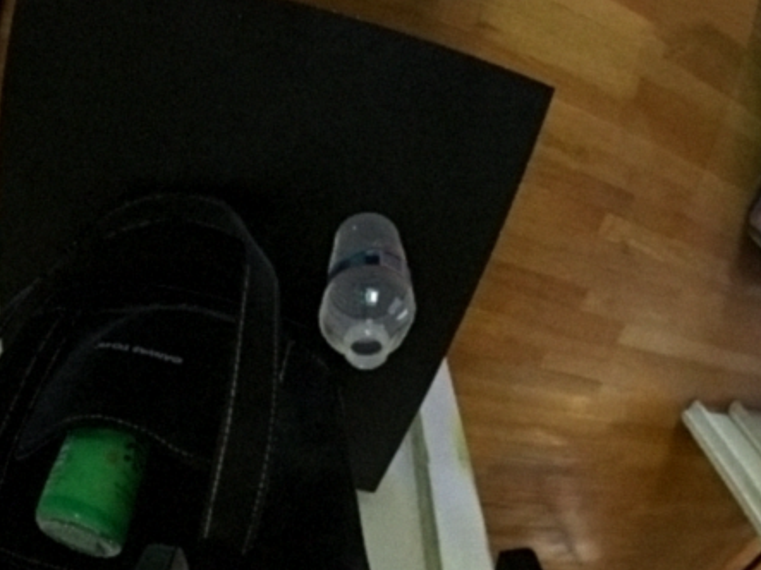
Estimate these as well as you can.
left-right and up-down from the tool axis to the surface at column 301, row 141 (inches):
left 1.7; up 3.8
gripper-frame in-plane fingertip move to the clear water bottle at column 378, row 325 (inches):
right 0.8; down 0.8
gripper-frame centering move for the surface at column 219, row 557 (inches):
left 3.0; down 5.8
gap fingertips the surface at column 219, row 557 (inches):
8.4
